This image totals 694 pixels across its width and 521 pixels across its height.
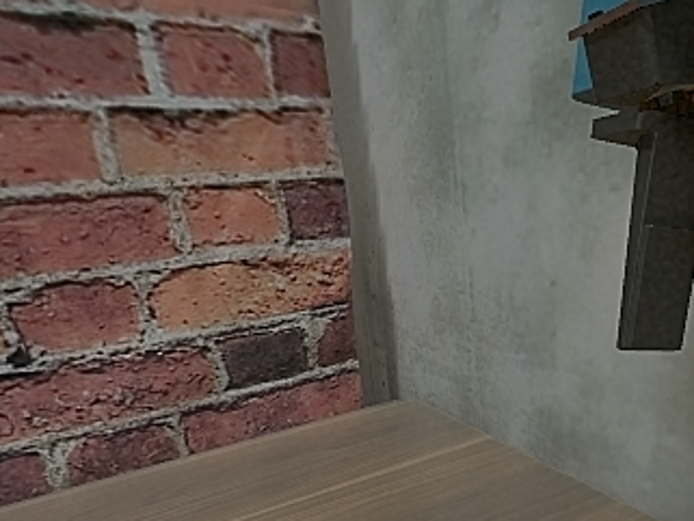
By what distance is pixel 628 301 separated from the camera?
0.172 meters

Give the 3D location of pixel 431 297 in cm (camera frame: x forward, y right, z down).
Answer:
(60.7, 9.9, 4.5)

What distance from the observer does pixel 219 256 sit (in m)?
0.616

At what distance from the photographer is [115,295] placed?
1.950 ft

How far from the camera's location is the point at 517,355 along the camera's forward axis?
465 mm

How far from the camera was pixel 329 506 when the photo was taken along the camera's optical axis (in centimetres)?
43.6

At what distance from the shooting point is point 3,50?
0.574 meters

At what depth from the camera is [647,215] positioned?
170 millimetres

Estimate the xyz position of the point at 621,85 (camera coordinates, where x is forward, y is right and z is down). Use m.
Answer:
(0.131, 0.066, -0.040)

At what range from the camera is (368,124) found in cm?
70.4

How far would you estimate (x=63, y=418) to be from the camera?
58.0cm
